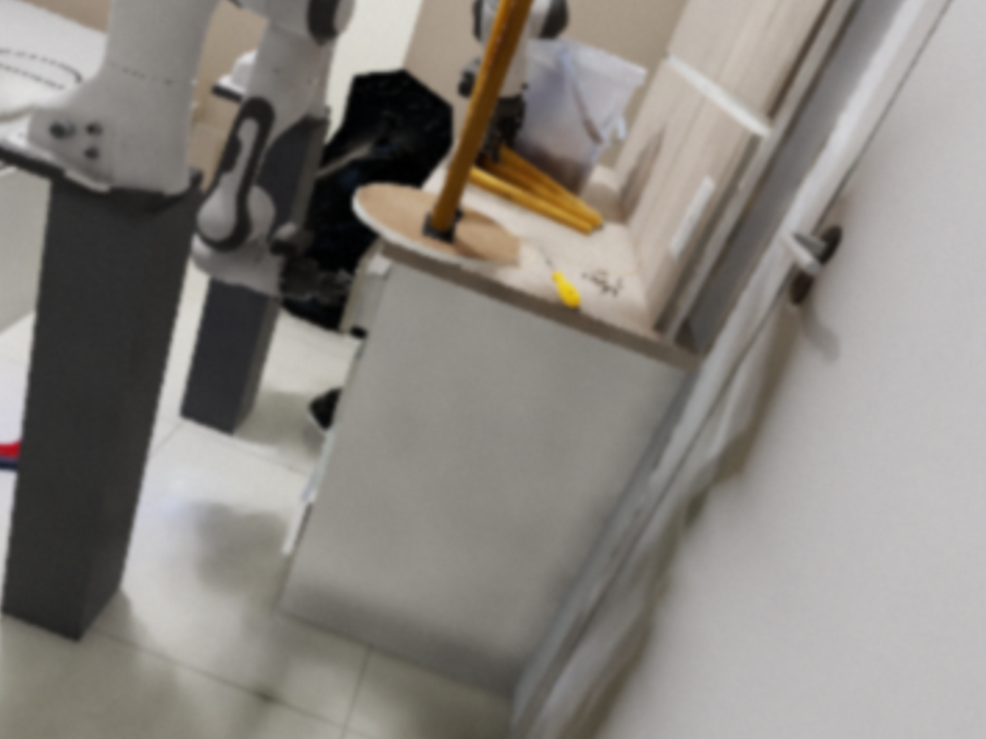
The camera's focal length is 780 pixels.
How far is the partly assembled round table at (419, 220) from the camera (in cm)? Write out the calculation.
True size: about 27.5 cm
Endpoints: (355, 197), (519, 256)
Size in the image = sqrt((519 - 355)^2 + (256 - 197)^2) = 174 px
Depth = focal length * true size / size in the image = 780 * 27.5 / 174 = 123.3 cm
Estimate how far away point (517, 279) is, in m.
1.180
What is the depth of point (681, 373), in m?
1.172
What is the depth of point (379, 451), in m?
1.315
